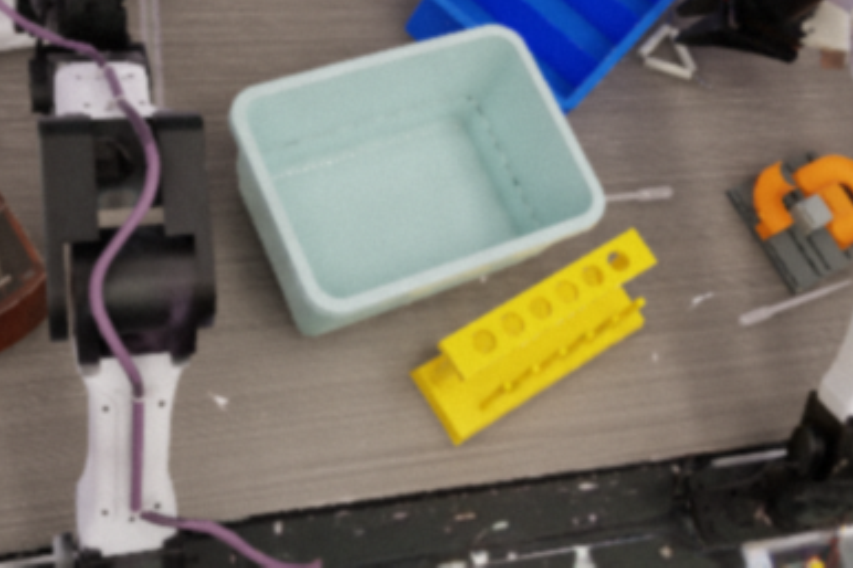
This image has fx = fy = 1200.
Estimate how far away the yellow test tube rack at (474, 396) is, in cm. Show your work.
Physical span: about 24.6 cm
Edge pixels: (431, 404), (656, 260)
Span in the image = sqrt((656 - 431)^2 + (404 - 260)^2) = 267 px
Distance from the camera = focal length * physical span / span in the image = 1200 * 24.6 / 267 = 110.6 cm
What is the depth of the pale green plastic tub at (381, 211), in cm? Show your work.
Physical span: about 29.2 cm
Edge pixels: (254, 222), (561, 111)
Span in the image = sqrt((561 - 254)^2 + (222 - 111)^2) = 326 px
Distance from the camera = focal length * physical span / span in the image = 1200 * 29.2 / 326 = 107.5 cm
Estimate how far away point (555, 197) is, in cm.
111.1
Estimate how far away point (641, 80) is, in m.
1.32
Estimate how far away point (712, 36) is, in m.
1.24
